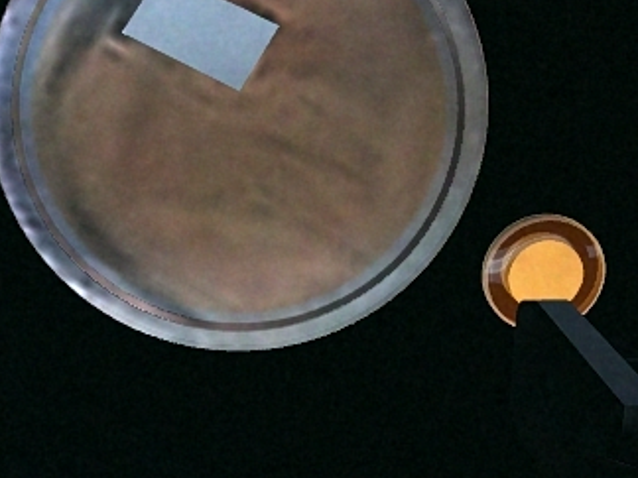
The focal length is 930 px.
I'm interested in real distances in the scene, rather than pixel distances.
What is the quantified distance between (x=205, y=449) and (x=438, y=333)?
6.7 centimetres

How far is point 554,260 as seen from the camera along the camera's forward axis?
0.225 meters

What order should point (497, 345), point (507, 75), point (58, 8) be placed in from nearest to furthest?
point (58, 8), point (507, 75), point (497, 345)

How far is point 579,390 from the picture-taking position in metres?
0.122

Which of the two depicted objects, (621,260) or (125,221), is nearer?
(125,221)

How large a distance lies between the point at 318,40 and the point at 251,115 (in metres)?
0.017

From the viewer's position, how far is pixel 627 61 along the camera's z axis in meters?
0.219

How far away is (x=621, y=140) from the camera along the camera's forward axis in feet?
0.736

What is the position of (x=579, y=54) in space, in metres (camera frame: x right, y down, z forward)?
(0.061, -0.043, 0.217)

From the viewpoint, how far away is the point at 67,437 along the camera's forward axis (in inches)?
9.28

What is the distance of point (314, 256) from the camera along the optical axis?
0.166 meters

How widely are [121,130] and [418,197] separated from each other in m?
0.053

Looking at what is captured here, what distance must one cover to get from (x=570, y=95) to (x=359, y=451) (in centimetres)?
10.4

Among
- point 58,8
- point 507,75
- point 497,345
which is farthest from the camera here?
point 497,345

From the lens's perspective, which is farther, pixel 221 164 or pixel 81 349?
pixel 81 349

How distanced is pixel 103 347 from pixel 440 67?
117 mm

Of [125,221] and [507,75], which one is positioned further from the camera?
[507,75]

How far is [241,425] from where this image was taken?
0.784 ft

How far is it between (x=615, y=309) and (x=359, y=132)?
10.9 cm

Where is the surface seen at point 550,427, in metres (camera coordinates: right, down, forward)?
(0.033, 0.027, 0.134)

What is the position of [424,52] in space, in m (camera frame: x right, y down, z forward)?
(0.018, -0.032, 0.157)

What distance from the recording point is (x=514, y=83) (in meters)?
0.218

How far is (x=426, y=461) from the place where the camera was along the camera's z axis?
24.7cm
